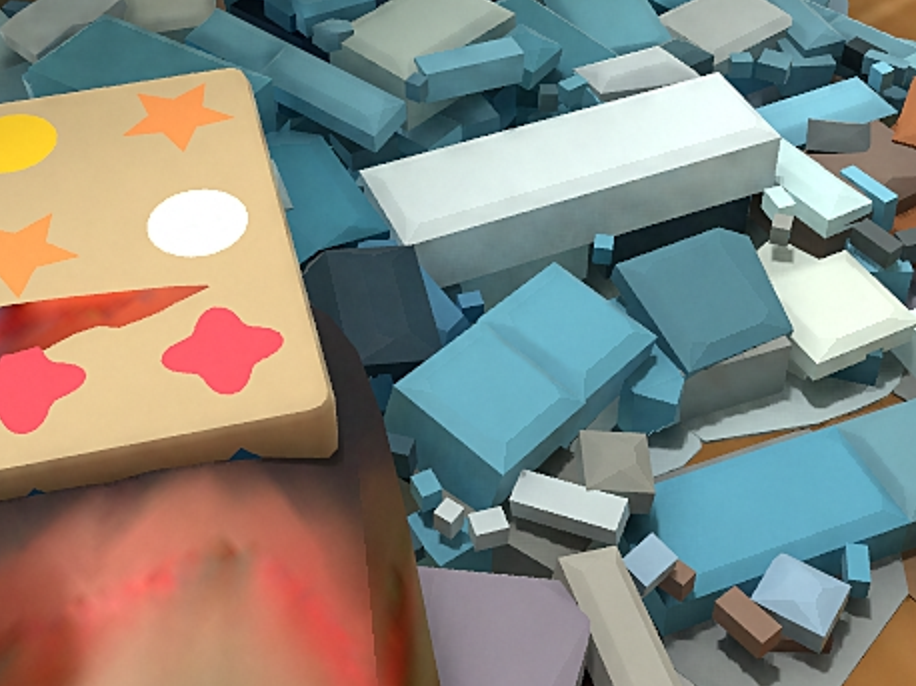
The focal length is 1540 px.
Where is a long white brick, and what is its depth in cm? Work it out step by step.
Position in the image: (519, 181)
Edges: (390, 232), (769, 124)
Apparent size = √((769 − 390)² + (232 − 124)²) = 394 px
Actual size ≈ 5.9 cm
Distance from the camera = focal length × actual size ÷ apparent size = 1540 × 5.9 ÷ 394 = 23.1 cm
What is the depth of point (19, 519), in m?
0.136
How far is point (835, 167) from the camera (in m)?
0.231
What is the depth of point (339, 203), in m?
0.215
